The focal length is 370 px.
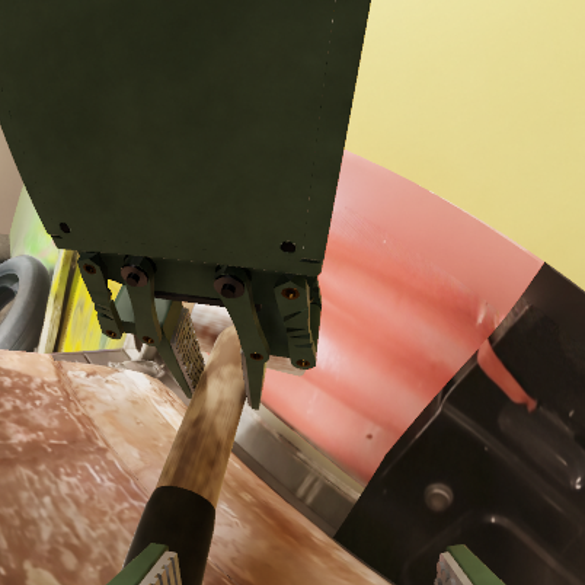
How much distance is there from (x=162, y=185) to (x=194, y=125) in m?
0.020

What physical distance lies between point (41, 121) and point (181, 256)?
0.057 metres

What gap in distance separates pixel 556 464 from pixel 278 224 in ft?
1.368

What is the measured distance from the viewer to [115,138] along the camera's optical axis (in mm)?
75

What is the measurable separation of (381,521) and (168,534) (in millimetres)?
363

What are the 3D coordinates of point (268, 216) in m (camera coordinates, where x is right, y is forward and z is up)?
(-0.006, 0.090, 0.019)

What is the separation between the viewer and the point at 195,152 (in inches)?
3.05

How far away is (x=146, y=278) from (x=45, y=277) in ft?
4.526

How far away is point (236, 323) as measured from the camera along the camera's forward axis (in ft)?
0.444

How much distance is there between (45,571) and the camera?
0.422 feet

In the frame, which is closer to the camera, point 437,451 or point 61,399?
point 61,399

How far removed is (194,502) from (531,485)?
379 mm

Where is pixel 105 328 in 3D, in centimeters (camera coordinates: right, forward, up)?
(-8.6, 15.3, -1.5)

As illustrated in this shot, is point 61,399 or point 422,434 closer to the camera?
point 61,399

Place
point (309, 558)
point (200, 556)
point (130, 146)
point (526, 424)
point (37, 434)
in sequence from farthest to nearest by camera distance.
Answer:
point (526, 424)
point (309, 558)
point (37, 434)
point (200, 556)
point (130, 146)

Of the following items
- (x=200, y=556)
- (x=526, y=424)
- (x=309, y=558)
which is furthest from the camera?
(x=526, y=424)

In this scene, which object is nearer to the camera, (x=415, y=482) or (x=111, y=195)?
(x=111, y=195)

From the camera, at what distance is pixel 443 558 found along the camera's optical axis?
2.55 inches

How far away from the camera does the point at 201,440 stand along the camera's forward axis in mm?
157

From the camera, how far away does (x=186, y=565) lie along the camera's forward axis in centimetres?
10.3

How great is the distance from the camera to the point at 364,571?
29.9 cm

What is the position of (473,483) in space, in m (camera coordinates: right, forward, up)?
(0.202, 0.331, -0.210)

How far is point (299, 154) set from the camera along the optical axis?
2.97 inches
